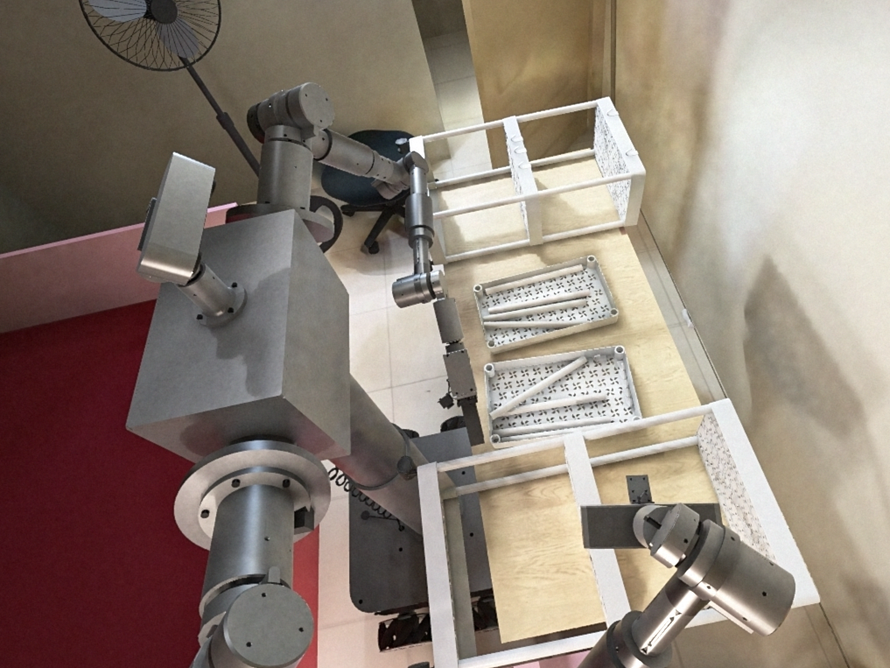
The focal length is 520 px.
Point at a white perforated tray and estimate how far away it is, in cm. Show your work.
Pixel: (620, 354)
Endpoints: (487, 406), (634, 386)
Size in the image = sqrt((634 - 487)**2 + (406 - 386)**2) = 148 px
True size ~ 34.1 cm
Depth = focal length * true size / size in the image = 520 * 34.1 / 148 = 119.8 cm
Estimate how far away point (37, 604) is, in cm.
152.0
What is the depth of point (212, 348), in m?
0.628
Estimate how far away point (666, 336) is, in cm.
126.3
